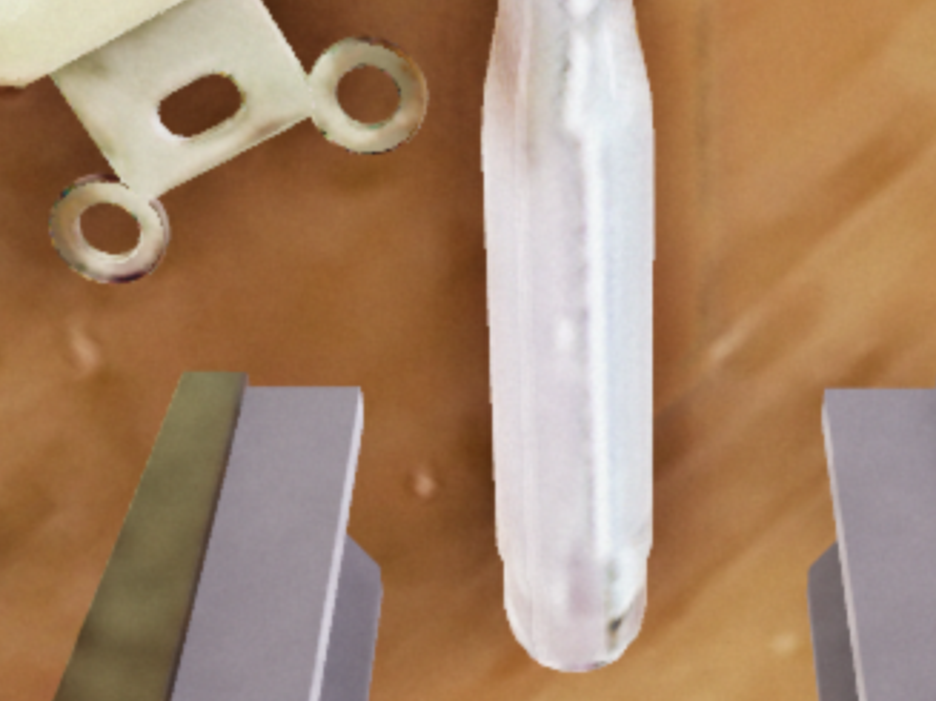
aim check on pixel (161, 72), tolerance 2 cm
(yes/no) no
If the end effector travels 7 cm straight along where it's pointed, does it stop short of the clear screwdriver? (yes/no) no
Between pixel (1, 147) and pixel (405, 75), which sits closer to the tool tip? pixel (405, 75)
How far does the arm still need to advance before the fingertips are even with pixel (161, 72) (centimetres)? Digits only. 3.0
